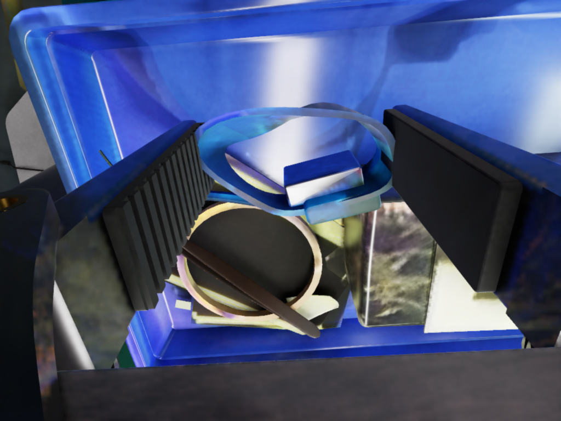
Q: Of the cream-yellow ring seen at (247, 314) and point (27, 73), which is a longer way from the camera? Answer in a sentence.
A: Of the cream-yellow ring seen at (247, 314) and point (27, 73), the more remote from the camera is the cream-yellow ring seen at (247, 314).
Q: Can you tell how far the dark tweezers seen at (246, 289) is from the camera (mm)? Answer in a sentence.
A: In this image, the depth of the dark tweezers seen at (246, 289) is roughly 194 millimeters.
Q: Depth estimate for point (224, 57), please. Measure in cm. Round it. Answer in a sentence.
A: In camera coordinates, point (224, 57) has a depth of 16 centimeters.
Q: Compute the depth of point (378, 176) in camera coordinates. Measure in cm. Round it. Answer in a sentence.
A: Point (378, 176) appears at a camera distance of 11 centimeters.
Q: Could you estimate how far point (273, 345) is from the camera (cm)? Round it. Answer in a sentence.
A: Point (273, 345) sits 23 centimeters from the camera.
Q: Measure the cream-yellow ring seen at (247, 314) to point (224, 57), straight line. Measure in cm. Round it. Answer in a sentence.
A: The cream-yellow ring seen at (247, 314) and point (224, 57) are 15 centimeters apart.
